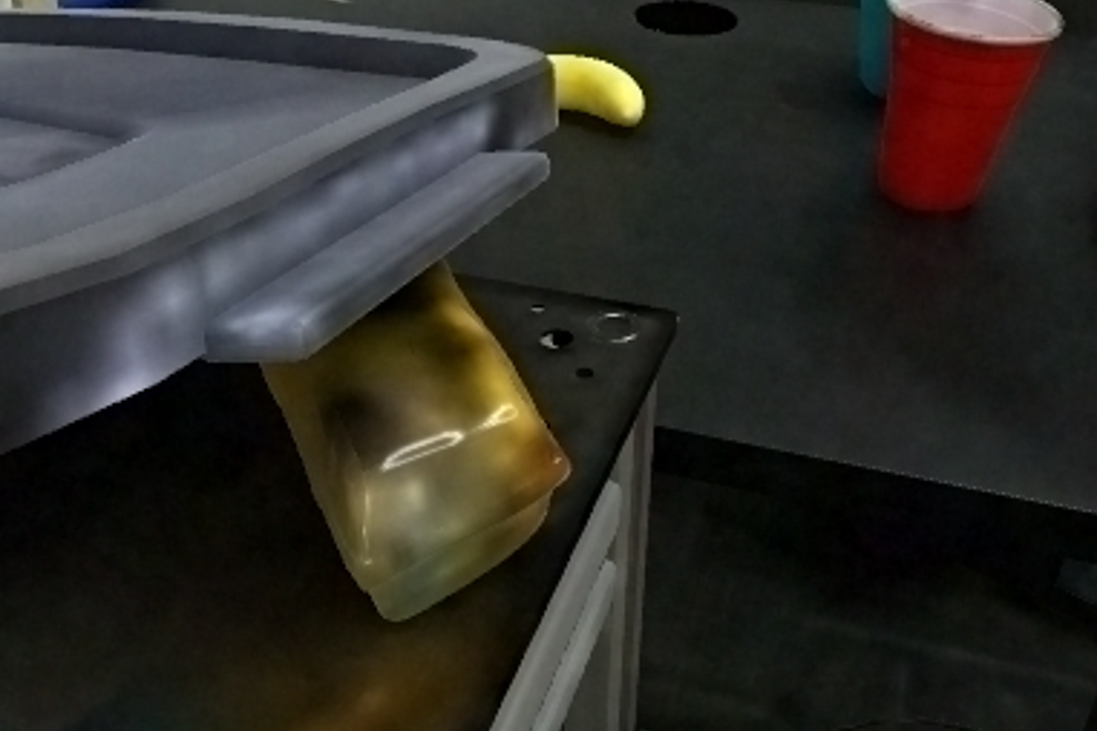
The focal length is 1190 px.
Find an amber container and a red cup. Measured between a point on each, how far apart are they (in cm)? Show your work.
Amber container: at (444, 507), depth: about 23.0 cm
Red cup: at (931, 151), depth: about 55.4 cm
Gap across the image: about 20.9 cm
Depth gap = 55.4 - 23.0 = 32.4 cm
Total distance = sqrt(gap across the image^2 + depth gap^2) = sqrt(20.9^2 + 32.4^2) = 38.6 cm
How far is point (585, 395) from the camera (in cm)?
30.8
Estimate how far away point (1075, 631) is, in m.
1.299
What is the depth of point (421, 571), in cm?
23.1
